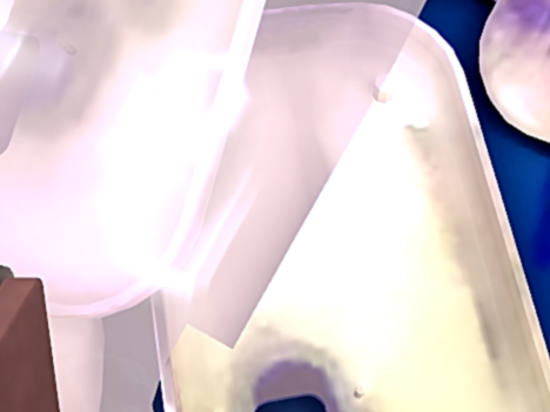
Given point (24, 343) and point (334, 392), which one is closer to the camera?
point (24, 343)

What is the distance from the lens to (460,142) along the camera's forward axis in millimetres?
127

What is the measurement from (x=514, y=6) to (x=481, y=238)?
35mm

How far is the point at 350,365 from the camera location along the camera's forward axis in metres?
0.12

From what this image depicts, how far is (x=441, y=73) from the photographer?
0.428 ft

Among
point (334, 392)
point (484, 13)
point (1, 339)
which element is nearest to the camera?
point (1, 339)

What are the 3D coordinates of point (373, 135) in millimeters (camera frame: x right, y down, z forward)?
(14, -10, 129)

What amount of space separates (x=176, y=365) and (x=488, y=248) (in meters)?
0.04

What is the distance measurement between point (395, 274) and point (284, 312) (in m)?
0.02

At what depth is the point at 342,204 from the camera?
4.91 inches

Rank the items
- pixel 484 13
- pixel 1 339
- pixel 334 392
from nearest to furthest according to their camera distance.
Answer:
1. pixel 1 339
2. pixel 334 392
3. pixel 484 13

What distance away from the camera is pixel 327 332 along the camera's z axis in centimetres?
11.8

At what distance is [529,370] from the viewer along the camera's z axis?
11.3cm

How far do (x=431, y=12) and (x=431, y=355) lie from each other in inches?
2.14

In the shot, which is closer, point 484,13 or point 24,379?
point 24,379

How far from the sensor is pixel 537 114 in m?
0.12

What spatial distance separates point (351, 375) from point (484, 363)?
0.02 meters

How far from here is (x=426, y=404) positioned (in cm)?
11.4

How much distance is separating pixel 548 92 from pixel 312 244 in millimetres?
38

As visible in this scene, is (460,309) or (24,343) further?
(460,309)

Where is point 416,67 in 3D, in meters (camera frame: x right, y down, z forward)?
(0.021, -0.021, 0.133)

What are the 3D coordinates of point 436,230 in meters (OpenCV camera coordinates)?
(0.022, 0.003, 0.124)

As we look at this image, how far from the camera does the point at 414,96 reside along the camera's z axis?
0.13m
